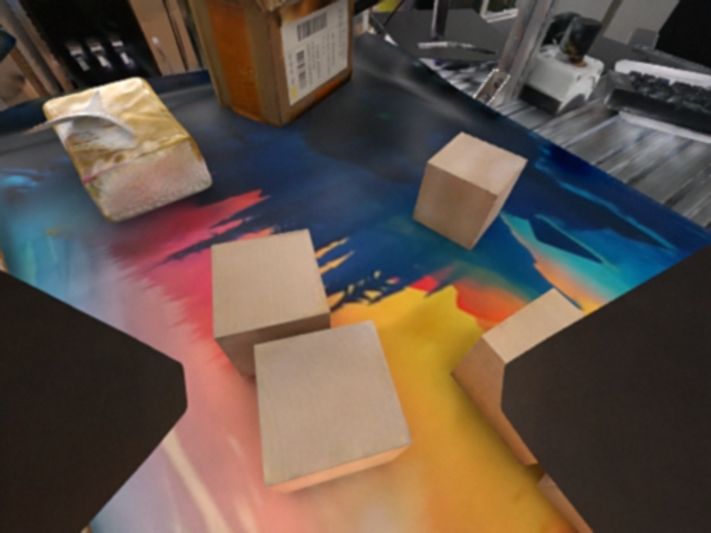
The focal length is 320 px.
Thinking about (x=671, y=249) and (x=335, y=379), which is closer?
(x=335, y=379)

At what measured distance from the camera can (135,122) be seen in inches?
10.53

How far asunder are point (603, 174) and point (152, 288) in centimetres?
44.0

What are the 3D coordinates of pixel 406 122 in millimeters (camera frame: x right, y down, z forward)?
(62, -176, 391)

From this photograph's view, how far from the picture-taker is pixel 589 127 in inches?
16.06

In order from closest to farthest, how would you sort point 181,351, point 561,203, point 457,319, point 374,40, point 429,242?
point 181,351, point 457,319, point 429,242, point 561,203, point 374,40

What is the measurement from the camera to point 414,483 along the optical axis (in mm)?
170

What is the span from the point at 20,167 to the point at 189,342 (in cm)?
27.7

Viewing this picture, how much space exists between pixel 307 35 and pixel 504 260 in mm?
305

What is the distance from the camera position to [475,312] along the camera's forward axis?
0.23m

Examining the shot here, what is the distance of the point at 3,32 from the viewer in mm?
619

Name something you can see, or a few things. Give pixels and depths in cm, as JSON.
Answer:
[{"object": "control box", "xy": [574, 77], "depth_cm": 38.3}, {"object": "black keyboard", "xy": [638, 93], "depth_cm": 40.6}, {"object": "wooden block", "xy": [314, 435], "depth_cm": 12.7}, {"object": "gold package", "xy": [145, 174], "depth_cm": 25.4}]

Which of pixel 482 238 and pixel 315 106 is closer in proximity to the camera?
pixel 482 238

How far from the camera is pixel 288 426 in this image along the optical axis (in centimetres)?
12.8

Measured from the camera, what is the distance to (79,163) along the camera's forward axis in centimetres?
24.2

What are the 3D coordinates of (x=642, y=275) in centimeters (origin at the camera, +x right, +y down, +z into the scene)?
(23.6, 0.7, 26.3)

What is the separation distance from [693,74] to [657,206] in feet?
1.19

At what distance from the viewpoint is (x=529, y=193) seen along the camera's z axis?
320 mm
